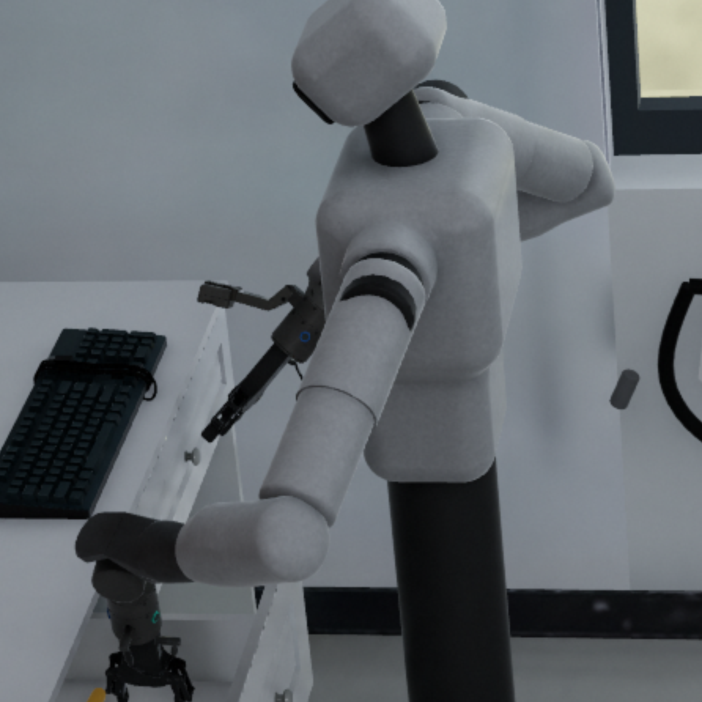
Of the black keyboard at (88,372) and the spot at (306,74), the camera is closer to the spot at (306,74).
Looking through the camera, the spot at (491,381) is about 3.60 m away.
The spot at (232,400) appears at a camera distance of 4.03 m.
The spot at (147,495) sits 3.87 m from the camera.
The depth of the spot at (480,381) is 3.57 m.
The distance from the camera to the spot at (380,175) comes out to 3.48 m.
